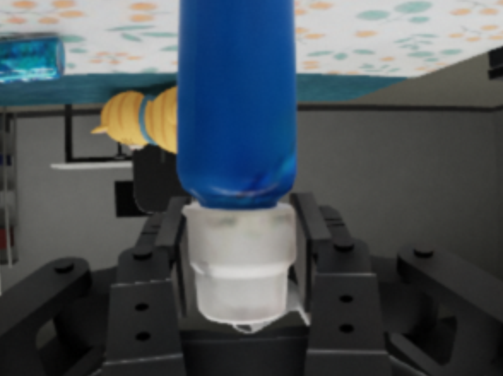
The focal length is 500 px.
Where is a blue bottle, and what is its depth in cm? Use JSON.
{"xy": [233, 164], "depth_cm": 12.9}
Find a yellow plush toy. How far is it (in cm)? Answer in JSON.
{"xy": [130, 115], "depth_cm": 70.5}
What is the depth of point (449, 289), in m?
0.094
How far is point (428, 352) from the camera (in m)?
0.103
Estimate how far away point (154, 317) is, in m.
0.082
